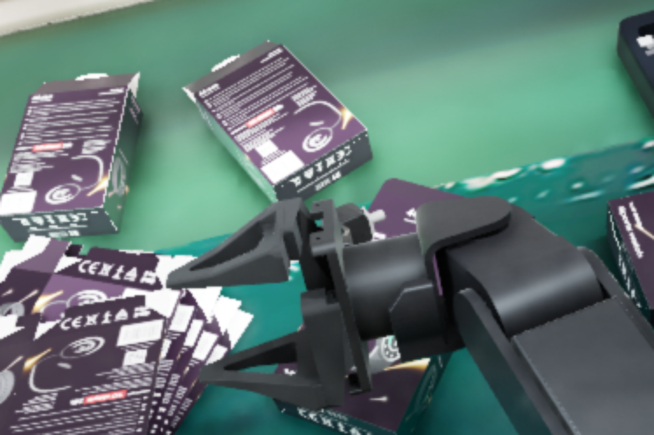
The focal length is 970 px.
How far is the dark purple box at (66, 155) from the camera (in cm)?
88.9
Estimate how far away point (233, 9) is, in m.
1.04
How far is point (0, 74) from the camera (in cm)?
103.1
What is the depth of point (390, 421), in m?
0.65
